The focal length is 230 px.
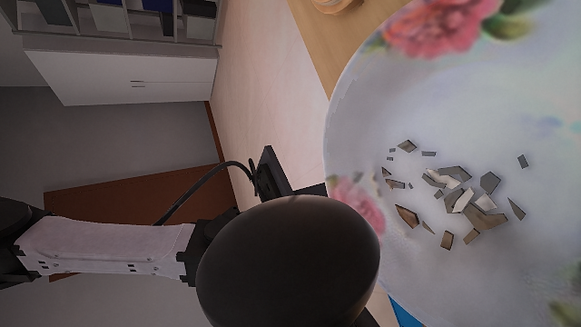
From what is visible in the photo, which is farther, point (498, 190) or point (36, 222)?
point (36, 222)

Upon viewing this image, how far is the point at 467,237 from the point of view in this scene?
15.1 cm

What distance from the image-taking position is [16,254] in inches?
10.81

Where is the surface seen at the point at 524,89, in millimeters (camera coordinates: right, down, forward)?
(118, -37, 117)

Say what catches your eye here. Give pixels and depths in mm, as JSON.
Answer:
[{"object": "black pestle", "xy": [315, 245], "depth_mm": 55}]

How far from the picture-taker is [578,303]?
0.105 m

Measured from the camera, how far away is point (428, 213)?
17.4 cm

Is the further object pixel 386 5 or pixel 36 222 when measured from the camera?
pixel 36 222

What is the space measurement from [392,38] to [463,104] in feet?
0.196

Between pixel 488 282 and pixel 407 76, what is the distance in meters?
0.137

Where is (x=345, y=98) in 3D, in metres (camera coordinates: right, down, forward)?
(0.045, -0.053, 0.190)

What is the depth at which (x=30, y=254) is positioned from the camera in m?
0.276

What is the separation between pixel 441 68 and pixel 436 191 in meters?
0.082

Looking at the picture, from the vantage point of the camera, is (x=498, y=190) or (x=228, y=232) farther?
(x=498, y=190)

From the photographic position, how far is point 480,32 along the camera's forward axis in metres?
0.118

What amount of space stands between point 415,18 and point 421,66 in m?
0.030

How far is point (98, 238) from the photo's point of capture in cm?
29.8

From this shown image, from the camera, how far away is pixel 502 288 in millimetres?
133
